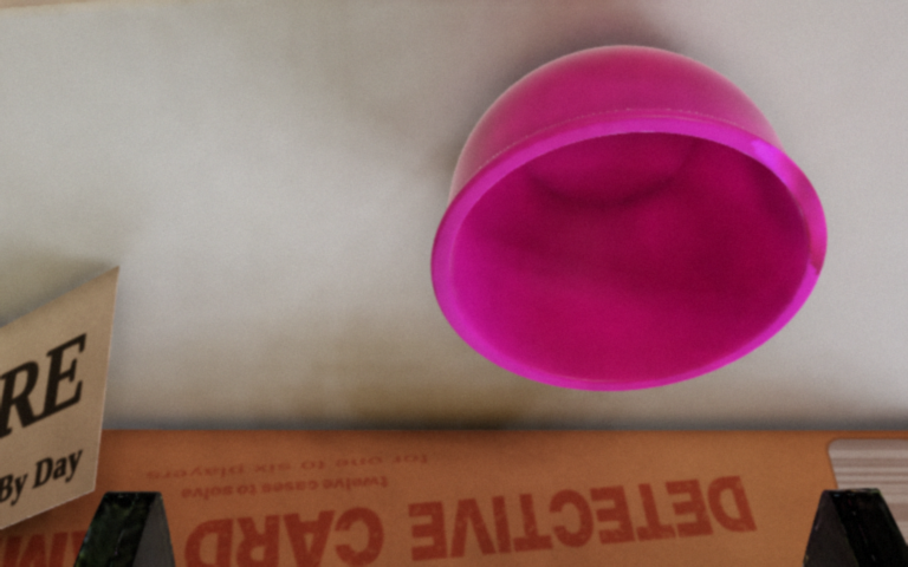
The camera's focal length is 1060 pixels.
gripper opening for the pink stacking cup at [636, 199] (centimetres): 5.8
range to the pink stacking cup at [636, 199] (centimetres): 19.4
